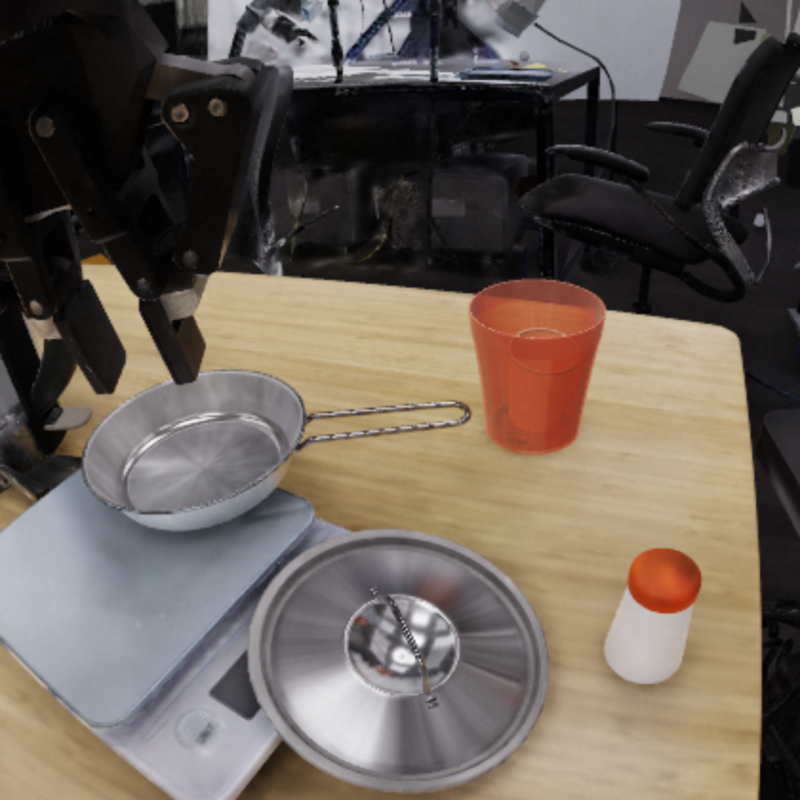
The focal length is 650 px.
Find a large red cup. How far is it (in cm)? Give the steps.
Pixel: (520, 412)
Edge pixels: (537, 280), (537, 454)
Size in the image = 454 - 280 = 174 px
Real size: about 10.4 cm
Depth = focal length * real size / size in the image = 650 * 10.4 / 174 = 38.9 cm
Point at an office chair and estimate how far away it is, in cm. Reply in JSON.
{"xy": [635, 235], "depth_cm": 140.3}
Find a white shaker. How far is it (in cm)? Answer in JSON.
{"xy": [665, 578], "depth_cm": 22.7}
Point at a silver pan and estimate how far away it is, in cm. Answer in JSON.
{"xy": [162, 477], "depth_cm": 31.4}
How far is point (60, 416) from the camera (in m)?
0.371
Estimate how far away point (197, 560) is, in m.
0.268
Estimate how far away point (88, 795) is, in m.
0.191
